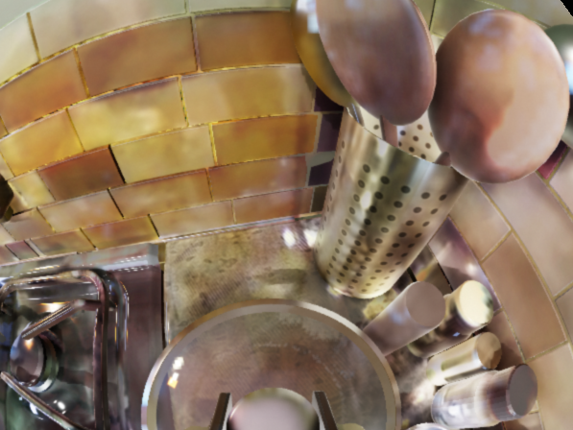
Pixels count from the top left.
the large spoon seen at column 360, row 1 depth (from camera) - 70 millimeters
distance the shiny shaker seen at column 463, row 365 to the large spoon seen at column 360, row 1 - 254 millimeters
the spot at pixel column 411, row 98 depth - 98 millimeters
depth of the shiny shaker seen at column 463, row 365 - 154 millimeters
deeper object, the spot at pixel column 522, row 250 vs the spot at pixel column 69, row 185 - The spot at pixel column 69, row 185
